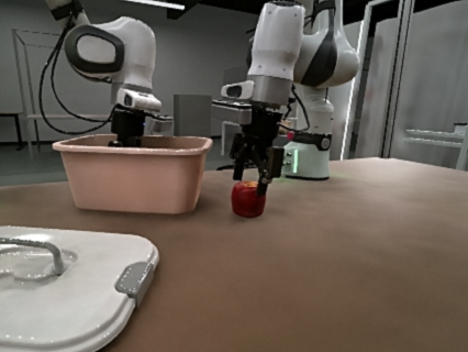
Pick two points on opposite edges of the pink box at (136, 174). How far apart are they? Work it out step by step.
Real span ≈ 28.2 cm
Endpoints: (66, 172), (201, 176)
Span in the image = sqrt((201 - 66)^2 + (176 - 172)^2) = 135 px
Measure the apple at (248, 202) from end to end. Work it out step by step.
Real span ≈ 8.1 cm
Endpoints: (248, 181), (248, 217)
Span in the image = 217 - 181 = 36 px
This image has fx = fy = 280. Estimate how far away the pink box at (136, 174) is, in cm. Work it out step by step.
Distance = focal length * real span / span in the image = 280 * 28.2 / 135 = 58.5 cm
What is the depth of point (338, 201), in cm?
70.2
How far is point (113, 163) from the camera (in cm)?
55.2
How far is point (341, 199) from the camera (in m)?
0.72
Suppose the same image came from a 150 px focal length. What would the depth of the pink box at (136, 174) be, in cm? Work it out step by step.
Distance = focal length * real span / span in the image = 150 * 28.2 / 135 = 31.3 cm
